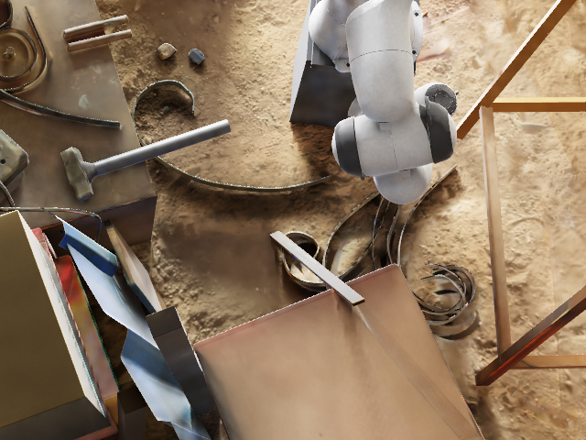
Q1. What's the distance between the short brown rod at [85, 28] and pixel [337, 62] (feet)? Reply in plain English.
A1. I'd say 1.6 feet.

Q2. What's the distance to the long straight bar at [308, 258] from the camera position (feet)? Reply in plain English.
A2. That's 11.1 feet.

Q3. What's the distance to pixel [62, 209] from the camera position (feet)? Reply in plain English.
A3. Depth: 10.4 feet.

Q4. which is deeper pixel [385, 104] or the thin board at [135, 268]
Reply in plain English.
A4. Looks like the thin board at [135, 268].

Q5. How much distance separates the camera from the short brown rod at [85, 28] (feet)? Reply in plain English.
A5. Roughly 10.9 feet from the viewpoint.

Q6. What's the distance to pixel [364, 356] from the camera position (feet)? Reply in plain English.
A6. That's 10.3 feet.

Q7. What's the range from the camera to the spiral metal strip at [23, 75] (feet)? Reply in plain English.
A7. Close to 10.7 feet.

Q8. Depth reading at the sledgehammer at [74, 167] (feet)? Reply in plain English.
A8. 10.5 feet, roughly.

